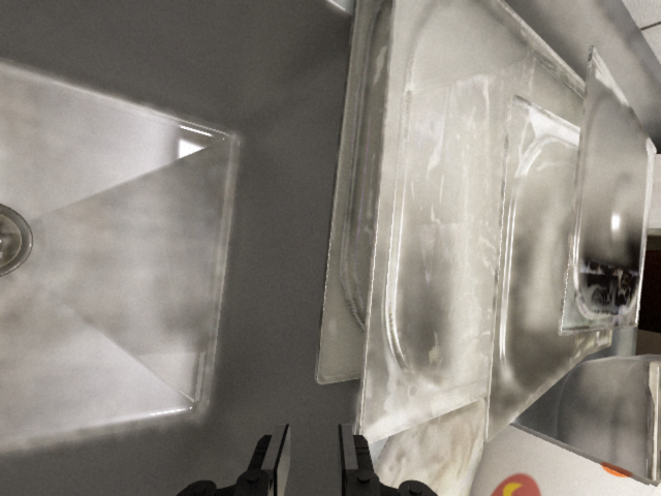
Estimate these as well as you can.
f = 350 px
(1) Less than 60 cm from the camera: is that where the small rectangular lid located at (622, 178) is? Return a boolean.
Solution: true
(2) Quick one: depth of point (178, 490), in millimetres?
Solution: approximately 315 mm
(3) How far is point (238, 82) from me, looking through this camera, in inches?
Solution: approximately 13.2 in
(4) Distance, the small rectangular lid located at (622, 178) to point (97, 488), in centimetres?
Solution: approximately 61.0 cm
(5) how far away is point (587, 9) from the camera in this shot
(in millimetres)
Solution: approximately 302 mm
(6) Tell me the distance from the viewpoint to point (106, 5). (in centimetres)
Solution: approximately 24.5 cm
